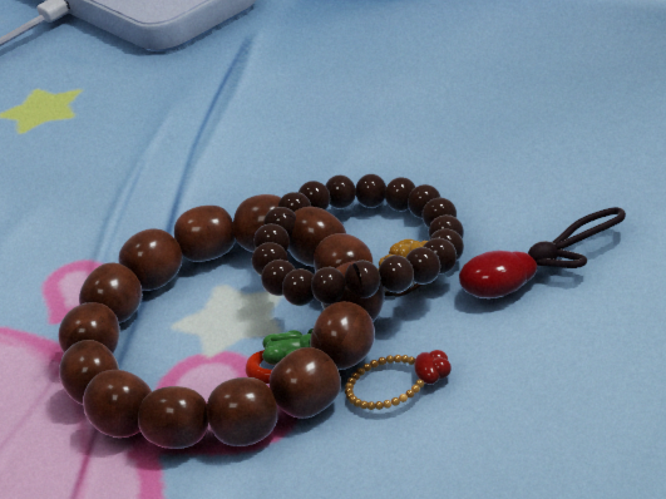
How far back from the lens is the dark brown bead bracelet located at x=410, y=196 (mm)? Roughly 570 mm.
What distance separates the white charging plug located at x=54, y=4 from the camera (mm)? I'd say 725 mm.
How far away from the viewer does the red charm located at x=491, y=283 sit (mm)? 526 mm or so.
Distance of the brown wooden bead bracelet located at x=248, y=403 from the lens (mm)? Around 495 mm.
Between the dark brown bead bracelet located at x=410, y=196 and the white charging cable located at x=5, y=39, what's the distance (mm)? About 214 mm apart.
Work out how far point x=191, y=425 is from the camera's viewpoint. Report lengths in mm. Depth: 499 mm.
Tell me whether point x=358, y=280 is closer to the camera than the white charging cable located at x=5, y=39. yes
